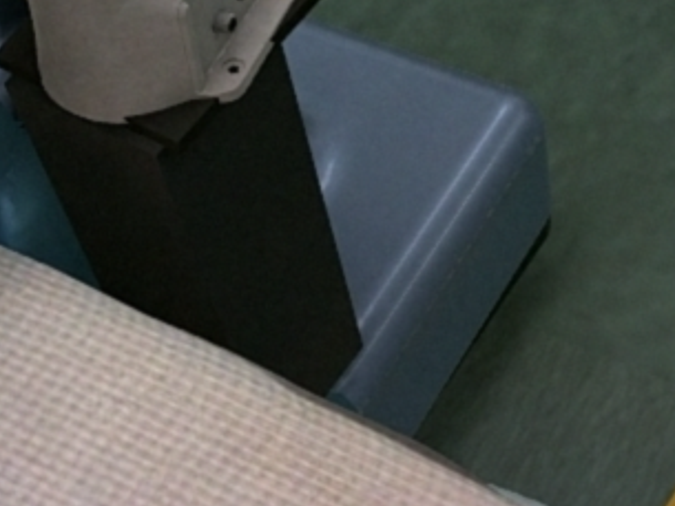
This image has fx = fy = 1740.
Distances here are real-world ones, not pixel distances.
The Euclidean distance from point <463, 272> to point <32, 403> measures 692 millimetres.
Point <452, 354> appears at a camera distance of 1774 millimetres.
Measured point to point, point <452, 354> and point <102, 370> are 712 millimetres apart.
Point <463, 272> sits 1720 millimetres from the camera.
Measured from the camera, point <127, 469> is 1068 millimetres away.
